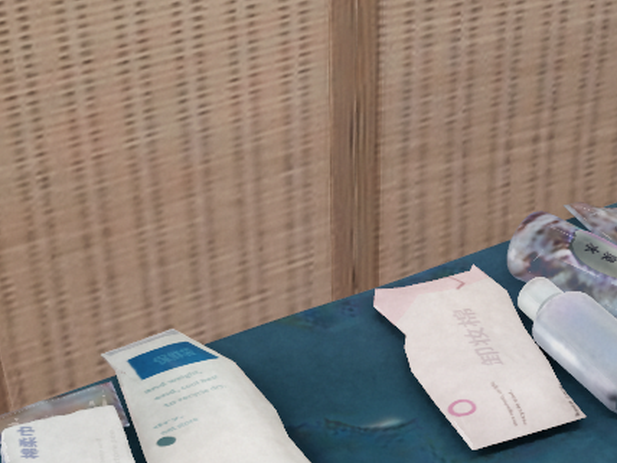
I'm trying to tell which is farther from the camera, the point at (565, 20) or the point at (506, 390). Tell me briefly.
That would be the point at (565, 20).
Range to the translucent bottle @ (561, 328), in millimeters? Tell me briefly.
Looks like 1036 mm.
Does the camera see the point at (280, 162) from a shorter distance than the point at (165, 369)? Write 1 for yes and 0 for no.
0
At what distance from the camera does the point at (522, 391) appear, in millimeters? Tell me briefly.
About 1007 mm.
Which is more close to camera, the point at (482, 352) or the point at (26, 82)? Tell me briefly.
That's the point at (482, 352).
What's the 3D distance the translucent bottle @ (561, 328) to the point at (482, 352), in millimeters? Tell me briefly.
Straight line: 57 mm.
Please compute the straight-line distance between the point at (26, 82) and the point at (522, 391). [millimeters] Tell me briefly.
Somewhere around 808 mm.
what's the real distance the point at (280, 162) to the point at (565, 20)
[millimeters] Tell me briefly.
Around 395 mm, point to point.
